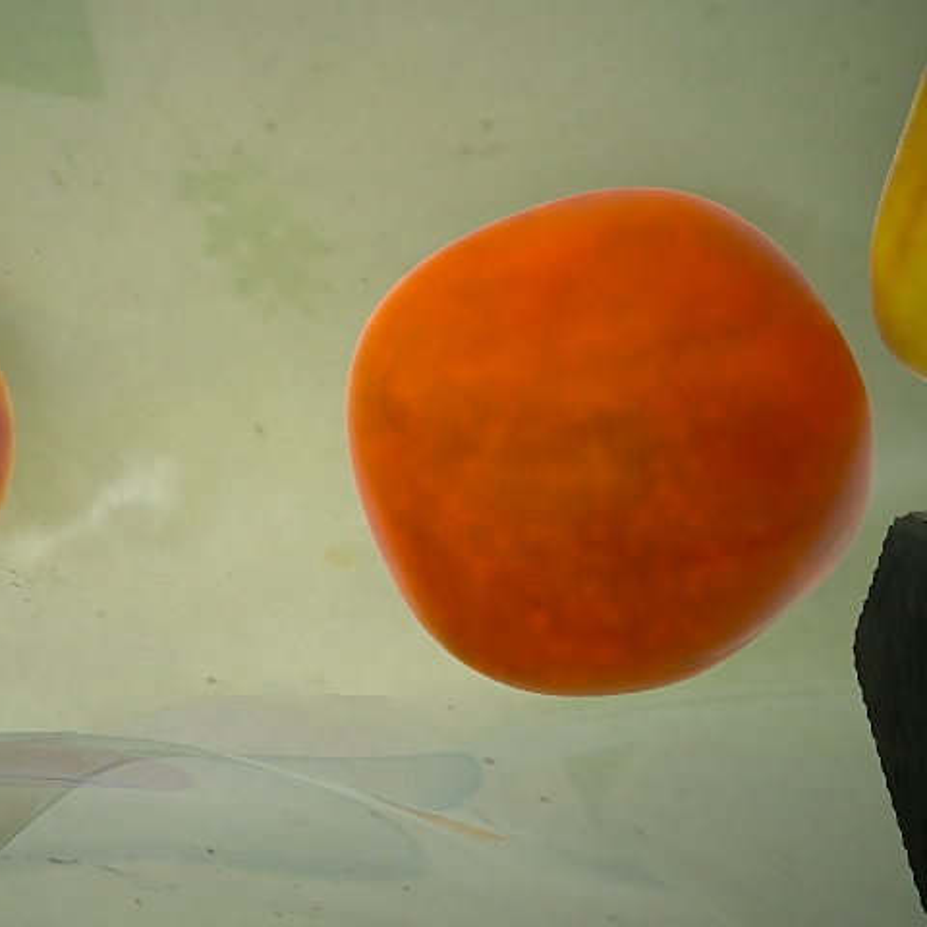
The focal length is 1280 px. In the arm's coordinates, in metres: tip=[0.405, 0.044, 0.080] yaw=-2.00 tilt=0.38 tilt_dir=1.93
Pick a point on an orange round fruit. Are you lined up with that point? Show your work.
Orange round fruit: at (524, 425)
Going straight down, the gripper lands: above the image
Gap right in the image ≈ 0.009 m
Gap up in the image ≈ -0.040 m
Image right, in the arm's axes = (cos(yaw), sin(yaw)) = (cos(-2.00), sin(-2.00)) = (-0.416, -0.909)
Image up, in the arm's axes = (-sin(yaw), cos(yaw)) = (0.909, -0.416)
Move = gap right × image right + gap up × image up = 0.009 × (-0.416, -0.909) + (-0.040) × (0.909, -0.416) = (-0.040, 0.008) m
Target = tip + move = (0.405, 0.044) + (-0.040, 0.008) = (0.365, 0.052) m
Distance to move = √((-0.040)² + 0.008²) = 0.041 m
Lined up (within 0.02 m)? 0.041 ≥ 0.02, so no
